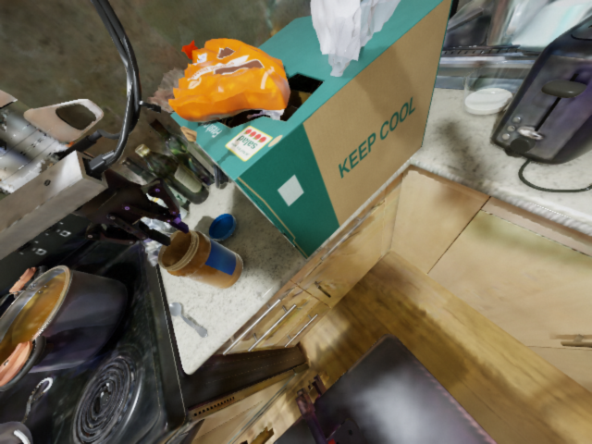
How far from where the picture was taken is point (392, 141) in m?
0.402

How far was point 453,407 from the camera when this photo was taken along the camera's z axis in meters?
0.268

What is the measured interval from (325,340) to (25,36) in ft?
5.027

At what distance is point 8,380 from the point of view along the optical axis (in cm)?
31.8

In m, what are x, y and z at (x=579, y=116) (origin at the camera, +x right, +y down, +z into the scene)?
(0.463, -0.173, 0.300)

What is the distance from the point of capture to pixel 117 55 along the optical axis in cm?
49.3

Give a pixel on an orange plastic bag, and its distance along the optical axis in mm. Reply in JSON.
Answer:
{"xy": [217, 82], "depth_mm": 290}

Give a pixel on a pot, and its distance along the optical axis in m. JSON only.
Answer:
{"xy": [88, 332], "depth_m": 0.432}

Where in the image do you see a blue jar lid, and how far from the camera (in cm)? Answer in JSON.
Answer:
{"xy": [224, 226], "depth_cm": 61.8}

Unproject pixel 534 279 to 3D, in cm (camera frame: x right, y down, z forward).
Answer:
(65.1, 15.8, 50.3)

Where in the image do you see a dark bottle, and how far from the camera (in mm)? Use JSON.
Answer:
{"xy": [148, 179], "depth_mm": 637}

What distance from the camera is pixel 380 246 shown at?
94.4 centimetres

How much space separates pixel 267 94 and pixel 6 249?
31.4cm

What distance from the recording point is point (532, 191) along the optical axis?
1.197 ft

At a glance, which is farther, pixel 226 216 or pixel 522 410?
pixel 522 410

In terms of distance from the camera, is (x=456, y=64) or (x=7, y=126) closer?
(x=7, y=126)

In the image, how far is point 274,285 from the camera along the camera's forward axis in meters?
0.455

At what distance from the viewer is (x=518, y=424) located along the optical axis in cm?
73.4

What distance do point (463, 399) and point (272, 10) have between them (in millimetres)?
1729

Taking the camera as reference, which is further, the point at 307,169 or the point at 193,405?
the point at 193,405

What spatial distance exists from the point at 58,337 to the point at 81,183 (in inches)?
19.11
